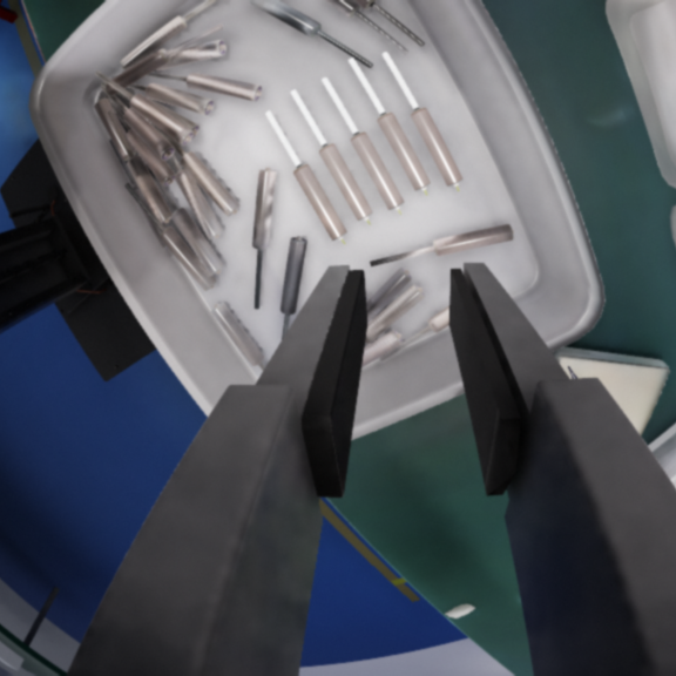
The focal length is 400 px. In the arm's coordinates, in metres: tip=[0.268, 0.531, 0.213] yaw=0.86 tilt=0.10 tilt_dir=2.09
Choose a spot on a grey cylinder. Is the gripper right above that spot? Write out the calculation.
Grey cylinder: at (292, 283)
Going straight down, the gripper lands at: (392, 212)
Error right in the picture ~ -0.062 m
Error up in the picture ~ -0.039 m
Picture right, in the arm's axes = (cos(yaw), sin(yaw)) = (cos(0.86), sin(0.86)) = (0.652, 0.758)
Picture up, in the arm's axes = (-sin(yaw), cos(yaw)) = (-0.758, 0.652)
Move = error right * picture right + error up * picture up = -0.062 * (0.652, 0.758) + (-0.039) * (-0.758, 0.652) = (-0.011, -0.072) m
Target = tip + move = (0.268, 0.531) + (-0.011, -0.072) = (0.257, 0.459) m
Length of the move = sqrt((-0.011)**2 + (-0.072)**2) = 0.073 m
Lined up (within 0.02 m)? 0.073 >= 0.02, so no
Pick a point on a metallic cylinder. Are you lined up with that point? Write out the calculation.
Metallic cylinder: at (266, 188)
Going straight down, the gripper lands at: (392, 212)
Error right in the picture ~ -0.073 m
Error up in the picture ~ 0.020 m
Picture right, in the arm's axes = (cos(yaw), sin(yaw)) = (cos(0.86), sin(0.86)) = (0.652, 0.758)
Picture up, in the arm's axes = (-sin(yaw), cos(yaw)) = (-0.758, 0.652)
Move = error right * picture right + error up * picture up = -0.073 * (0.652, 0.758) + 0.020 * (-0.758, 0.652) = (-0.063, -0.042) m
Target = tip + move = (0.268, 0.531) + (-0.063, -0.042) = (0.205, 0.489) m
Length of the move = sqrt((-0.063)**2 + (-0.042)**2) = 0.076 m
Lined up (within 0.02 m)? 0.076 >= 0.02, so no
